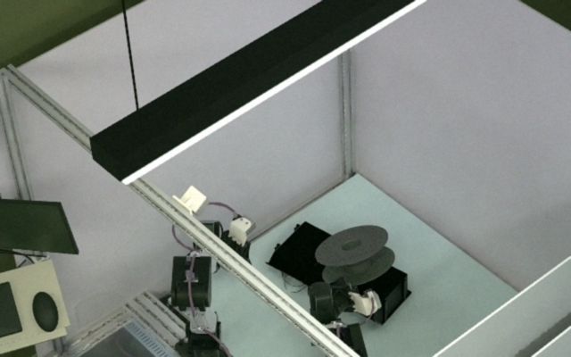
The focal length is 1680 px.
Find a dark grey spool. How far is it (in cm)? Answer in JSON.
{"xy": [354, 244], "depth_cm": 447.5}
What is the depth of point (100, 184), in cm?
424.6
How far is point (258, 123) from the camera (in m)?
4.543
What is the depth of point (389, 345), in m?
4.435
